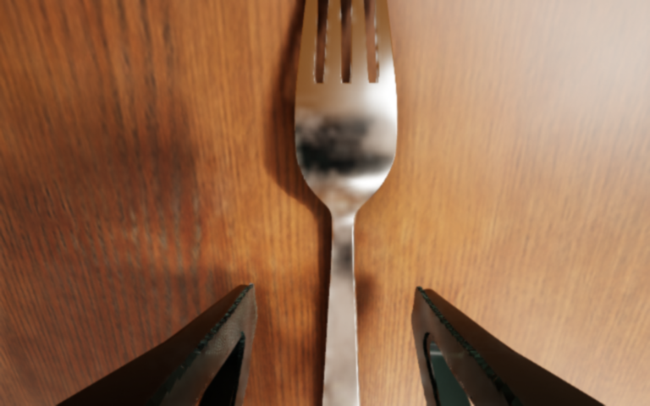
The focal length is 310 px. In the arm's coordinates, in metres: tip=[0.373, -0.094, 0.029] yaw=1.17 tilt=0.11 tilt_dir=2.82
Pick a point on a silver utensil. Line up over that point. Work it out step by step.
Silver utensil: at (364, 122)
Where the gripper would land: (334, 285)
Offset right in the image ≈ 0.007 m
Offset up in the image ≈ 0.055 m
Image right, in the arm's axes = (cos(yaw), sin(yaw)) = (cos(1.17), sin(1.17)) = (0.390, 0.921)
Image up, in the arm's axes = (-sin(yaw), cos(yaw)) = (-0.921, 0.390)
Move = offset right · image right + offset up · image up = 0.007 · (0.390, 0.921) + 0.055 · (-0.921, 0.390) = (-0.048, 0.028) m
Goal = tip + move = (0.373, -0.094) + (-0.048, 0.028) = (0.325, -0.066) m
Length of the move = √((-0.048)² + 0.028²) = 0.056 m
Lined up before the move (within 0.02 m)? 0.056 ≥ 0.02, so no
